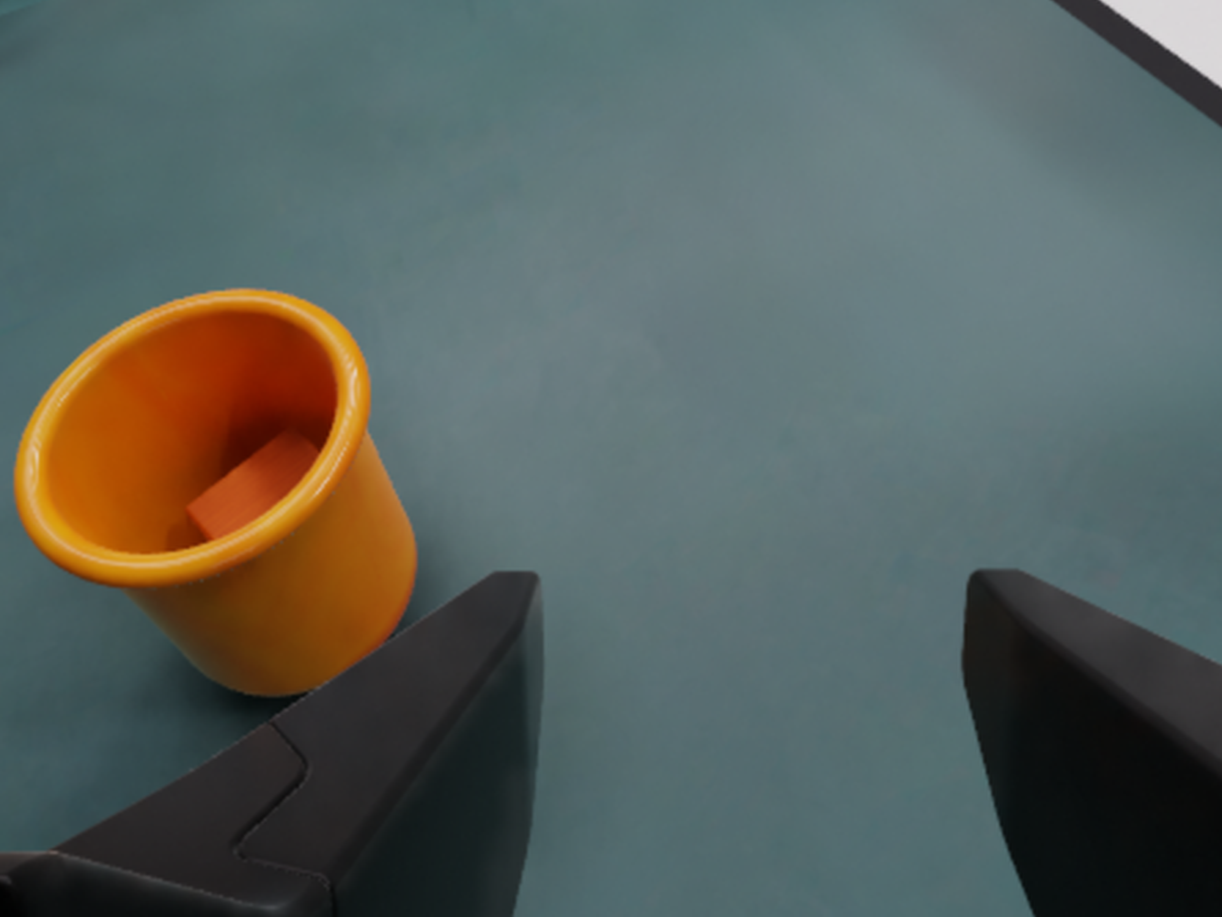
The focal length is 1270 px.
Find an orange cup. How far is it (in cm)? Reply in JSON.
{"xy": [237, 597], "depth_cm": 21.0}
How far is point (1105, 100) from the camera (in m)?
0.329
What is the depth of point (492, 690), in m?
0.084
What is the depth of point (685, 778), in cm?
23.0
